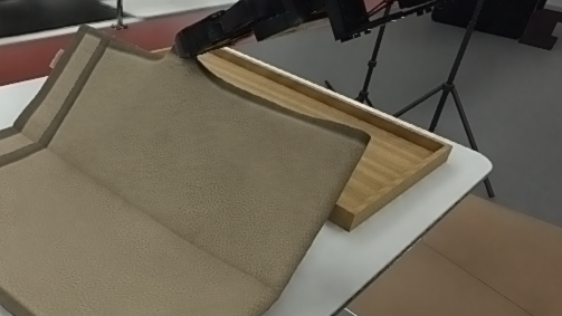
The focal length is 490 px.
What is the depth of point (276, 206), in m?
0.463
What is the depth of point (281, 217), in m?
0.455
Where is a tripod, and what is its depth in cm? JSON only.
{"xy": [448, 86], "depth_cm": 216.5}
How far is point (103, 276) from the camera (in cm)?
44.1
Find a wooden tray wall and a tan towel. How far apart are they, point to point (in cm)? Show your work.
Wooden tray wall: pixel (429, 145), depth ≈ 70.5 cm
Tan towel: pixel (155, 279), depth ≈ 44.2 cm
Offset in the image plane ≈ 39.1 cm
Depth offset = 70.5 - 44.2 = 26.3 cm
Total distance = √(offset in the image plane² + depth offset²) = √(39.1² + 26.3²) = 47.1 cm
